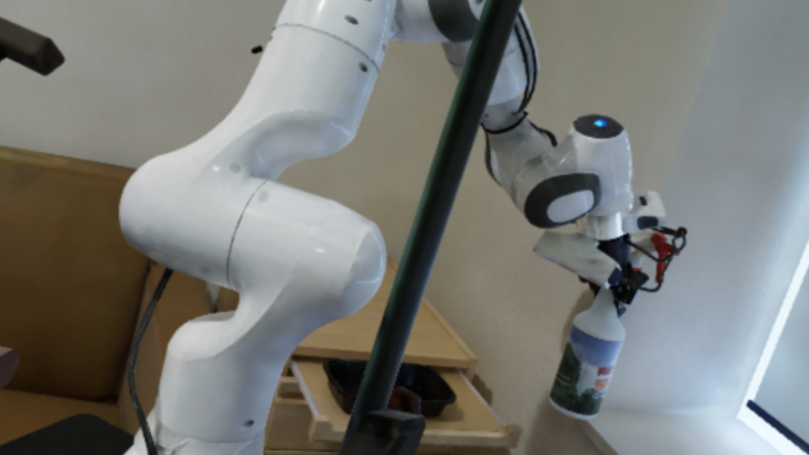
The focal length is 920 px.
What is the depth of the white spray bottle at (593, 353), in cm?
145.5
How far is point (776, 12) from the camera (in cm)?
149.7
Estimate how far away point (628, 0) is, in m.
1.703
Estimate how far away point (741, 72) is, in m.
1.510
